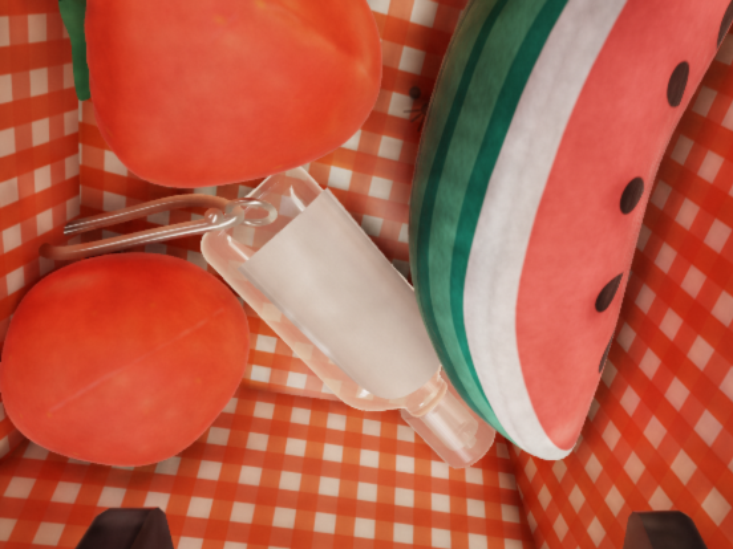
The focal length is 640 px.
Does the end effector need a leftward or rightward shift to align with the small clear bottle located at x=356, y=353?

The small clear bottle located at x=356, y=353? left.

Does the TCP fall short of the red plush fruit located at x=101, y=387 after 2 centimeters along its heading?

Yes

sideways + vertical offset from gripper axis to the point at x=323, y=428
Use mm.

The in-plane displacement from the gripper axis to the point at x=323, y=428 amounts to 26 millimeters to the left and 52 millimeters down.

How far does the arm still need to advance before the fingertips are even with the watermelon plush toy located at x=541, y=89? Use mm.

50 millimeters more.

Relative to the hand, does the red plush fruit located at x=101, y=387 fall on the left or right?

Left, as far as I can tell.

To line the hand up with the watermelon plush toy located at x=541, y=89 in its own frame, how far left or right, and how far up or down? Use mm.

In the gripper's own frame, pointing the fingers straight at the watermelon plush toy located at x=541, y=89 calls for a shift of 23 millimeters to the right and 48 millimeters up.

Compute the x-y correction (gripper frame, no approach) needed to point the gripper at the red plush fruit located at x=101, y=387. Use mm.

The in-plane displacement from the gripper axis to the red plush fruit located at x=101, y=387 amounts to 63 millimeters to the left and 11 millimeters down.

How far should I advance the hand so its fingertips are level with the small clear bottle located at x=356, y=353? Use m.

Approx. 0.080 meters.

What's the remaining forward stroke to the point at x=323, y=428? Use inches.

3.6 inches or so.

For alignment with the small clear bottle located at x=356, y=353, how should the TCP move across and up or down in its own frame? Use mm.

It's 14 millimeters to the left and 20 millimeters down.

